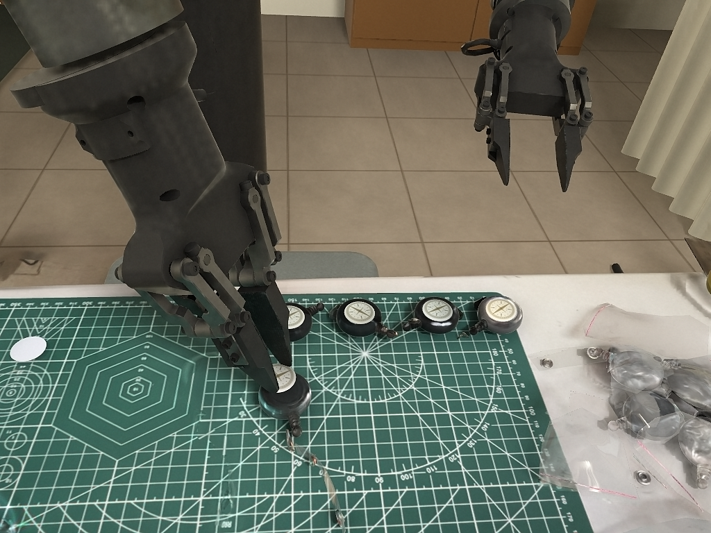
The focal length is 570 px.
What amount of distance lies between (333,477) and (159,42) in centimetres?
24.3

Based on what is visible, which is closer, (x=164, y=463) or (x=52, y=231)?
(x=164, y=463)

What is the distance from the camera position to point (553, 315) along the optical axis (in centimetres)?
44.2

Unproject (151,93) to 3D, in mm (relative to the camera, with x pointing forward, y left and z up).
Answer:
(223, 80, 68)

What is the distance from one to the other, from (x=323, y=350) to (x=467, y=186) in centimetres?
165.6

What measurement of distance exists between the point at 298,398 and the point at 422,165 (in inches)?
70.13

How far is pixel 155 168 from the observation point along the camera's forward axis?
0.240 metres

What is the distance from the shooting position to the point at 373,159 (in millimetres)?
2057

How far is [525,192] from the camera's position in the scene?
6.429ft

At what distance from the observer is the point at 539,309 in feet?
1.461

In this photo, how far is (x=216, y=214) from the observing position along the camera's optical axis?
0.276 m

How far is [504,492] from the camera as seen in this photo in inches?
12.89

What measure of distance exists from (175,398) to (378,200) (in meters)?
1.547

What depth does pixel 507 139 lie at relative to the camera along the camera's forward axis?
448 millimetres

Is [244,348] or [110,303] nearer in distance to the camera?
[244,348]

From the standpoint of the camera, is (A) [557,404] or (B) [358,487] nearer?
(B) [358,487]

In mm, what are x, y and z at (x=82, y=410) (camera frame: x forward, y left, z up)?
(349, 168, -89)
